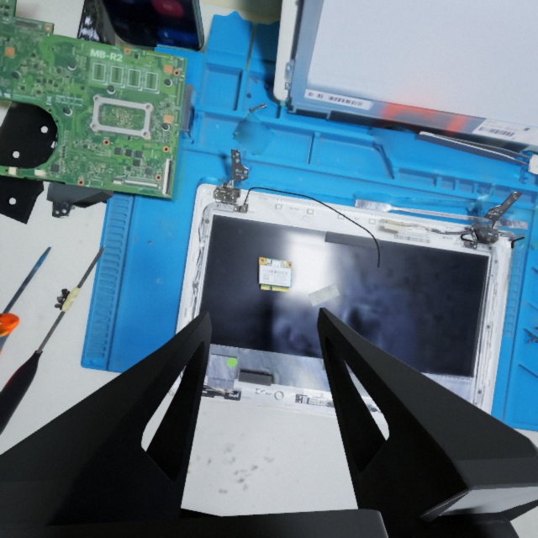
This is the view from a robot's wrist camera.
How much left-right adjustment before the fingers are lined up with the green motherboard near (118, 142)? 11.9 cm to the left
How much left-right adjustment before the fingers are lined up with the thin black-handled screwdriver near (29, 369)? 21.0 cm to the left
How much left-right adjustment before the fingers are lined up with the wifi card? 0.8 cm to the right
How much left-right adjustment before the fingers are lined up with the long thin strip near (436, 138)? 16.5 cm to the right
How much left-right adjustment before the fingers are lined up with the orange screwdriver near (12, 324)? 22.3 cm to the left
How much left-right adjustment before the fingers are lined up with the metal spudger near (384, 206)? 11.6 cm to the right
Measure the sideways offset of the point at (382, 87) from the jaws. 9.9 cm to the right
